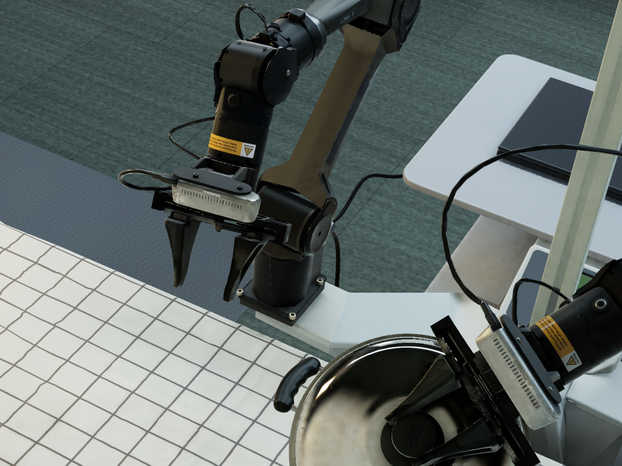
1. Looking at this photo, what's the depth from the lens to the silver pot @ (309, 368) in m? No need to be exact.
It's roughly 1.2 metres from the lens.
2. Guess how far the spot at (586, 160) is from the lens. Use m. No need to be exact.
I'd estimate 1.2 metres.
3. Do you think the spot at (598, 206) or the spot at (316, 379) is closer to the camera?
The spot at (316, 379) is nearer the lens.
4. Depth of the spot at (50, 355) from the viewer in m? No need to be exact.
That's 1.4 metres.
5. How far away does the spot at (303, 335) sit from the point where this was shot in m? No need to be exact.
It's 1.5 metres away.
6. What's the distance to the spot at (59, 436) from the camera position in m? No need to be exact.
Maybe 1.3 metres.
